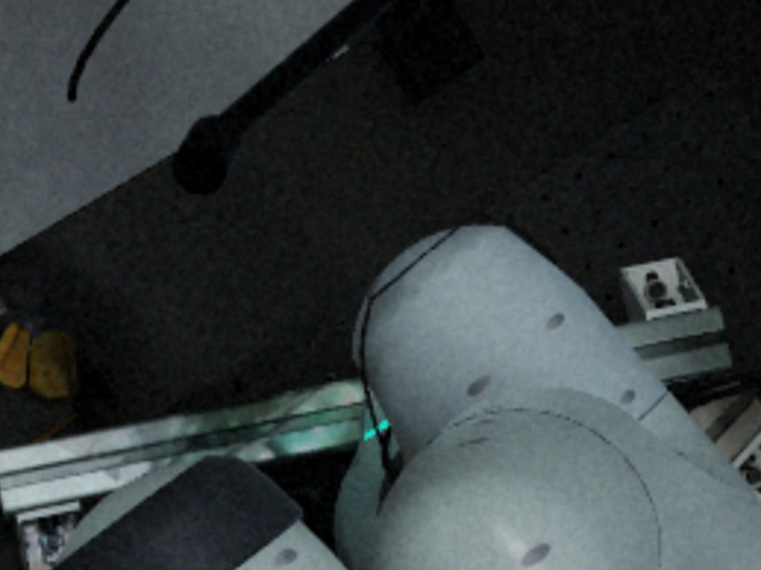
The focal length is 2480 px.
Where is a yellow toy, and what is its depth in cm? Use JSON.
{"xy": [7, 354], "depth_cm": 153.5}
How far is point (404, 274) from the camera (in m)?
1.142
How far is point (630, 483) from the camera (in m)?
0.949
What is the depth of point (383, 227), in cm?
157.0
